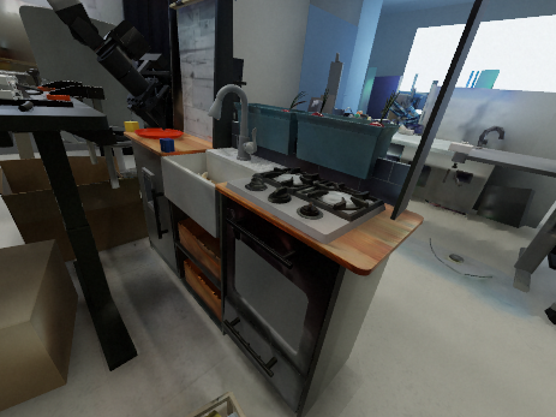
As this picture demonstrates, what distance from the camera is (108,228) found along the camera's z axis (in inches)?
44.93

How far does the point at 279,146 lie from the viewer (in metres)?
0.721

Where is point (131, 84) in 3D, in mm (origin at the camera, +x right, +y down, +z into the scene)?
(-386, -325, 626)

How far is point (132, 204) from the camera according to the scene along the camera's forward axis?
1179 millimetres

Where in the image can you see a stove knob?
(284, 196)

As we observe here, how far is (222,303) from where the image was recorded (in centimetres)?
74.4

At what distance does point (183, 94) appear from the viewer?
1060mm

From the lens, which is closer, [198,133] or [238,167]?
[238,167]

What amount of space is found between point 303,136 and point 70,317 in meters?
0.957

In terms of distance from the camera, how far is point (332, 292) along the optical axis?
1.353ft

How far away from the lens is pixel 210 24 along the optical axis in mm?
814

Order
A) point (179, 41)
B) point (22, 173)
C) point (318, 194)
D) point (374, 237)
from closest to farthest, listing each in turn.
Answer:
point (374, 237), point (318, 194), point (179, 41), point (22, 173)

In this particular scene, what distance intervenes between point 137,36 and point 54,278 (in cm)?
73.3

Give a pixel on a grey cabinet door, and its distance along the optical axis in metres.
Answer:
(165, 238), 1.005 metres

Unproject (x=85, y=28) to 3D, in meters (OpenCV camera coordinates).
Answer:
(-0.422, -0.395, 0.525)

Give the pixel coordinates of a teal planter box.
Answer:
(359, 140)

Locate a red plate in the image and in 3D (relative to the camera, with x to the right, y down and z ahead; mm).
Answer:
(149, 132), at (-553, -324, 1016)

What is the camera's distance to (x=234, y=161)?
765 millimetres

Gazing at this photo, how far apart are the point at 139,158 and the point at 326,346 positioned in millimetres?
964

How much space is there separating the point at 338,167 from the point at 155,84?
1.815 ft

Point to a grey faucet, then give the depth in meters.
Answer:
[219, 99], 0.681 meters

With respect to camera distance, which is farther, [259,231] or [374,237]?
[259,231]
